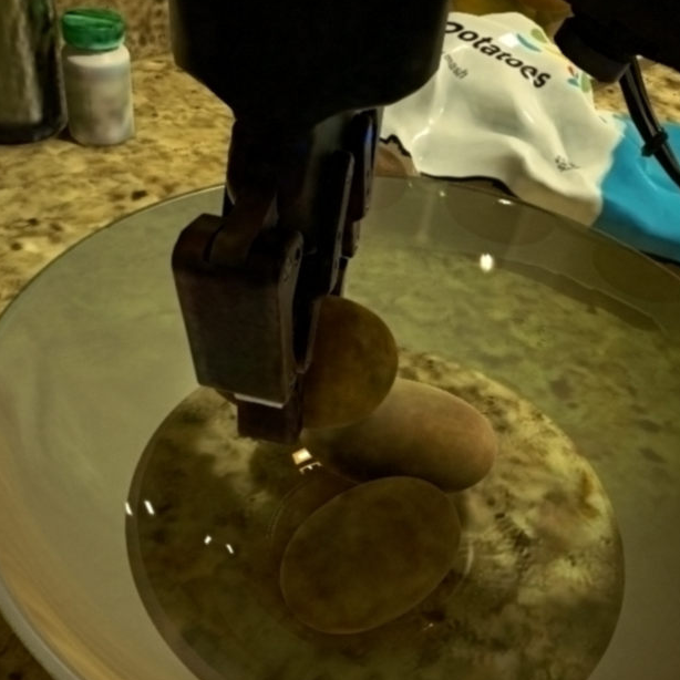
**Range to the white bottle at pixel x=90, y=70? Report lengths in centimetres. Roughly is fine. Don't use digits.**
fifty-five centimetres

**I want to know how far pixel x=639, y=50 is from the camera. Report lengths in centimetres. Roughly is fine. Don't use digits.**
fifteen centimetres

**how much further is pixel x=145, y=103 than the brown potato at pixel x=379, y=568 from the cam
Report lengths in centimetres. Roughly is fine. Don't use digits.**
thirty-seven centimetres

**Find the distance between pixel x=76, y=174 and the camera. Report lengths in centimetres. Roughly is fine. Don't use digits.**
fifty-six centimetres

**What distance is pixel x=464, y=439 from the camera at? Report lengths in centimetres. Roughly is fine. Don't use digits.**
thirty-four centimetres

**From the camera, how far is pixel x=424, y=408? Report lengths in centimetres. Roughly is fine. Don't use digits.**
thirty-four centimetres

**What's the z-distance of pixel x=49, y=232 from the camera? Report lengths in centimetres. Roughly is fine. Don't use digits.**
fifty-one centimetres

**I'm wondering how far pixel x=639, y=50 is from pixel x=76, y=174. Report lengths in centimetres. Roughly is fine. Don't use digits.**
forty-eight centimetres

